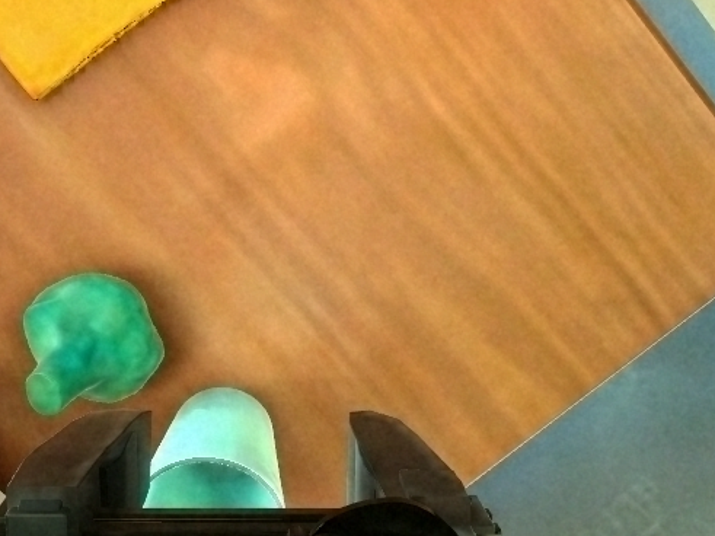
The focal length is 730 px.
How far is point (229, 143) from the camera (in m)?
0.266
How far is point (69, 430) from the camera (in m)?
0.161
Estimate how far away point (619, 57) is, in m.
0.257
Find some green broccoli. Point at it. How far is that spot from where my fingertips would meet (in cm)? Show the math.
Where the fingertips would meet: pixel (247, 451), depth: about 18.4 cm
Green broccoli: pixel (83, 313), depth: about 24.8 cm
Ahead = object depth - fingertip depth = 24.8 - 18.4 = 6.4 cm
Right of the fingertips: about -5.8 cm
Down from the fingertips: about -3.0 cm
Distance = sqrt(ahead^2 + right^2 + down^2) = sqrt(6.4^2 + (-5.8)^2 + (-3.0)^2) = 9.1 cm
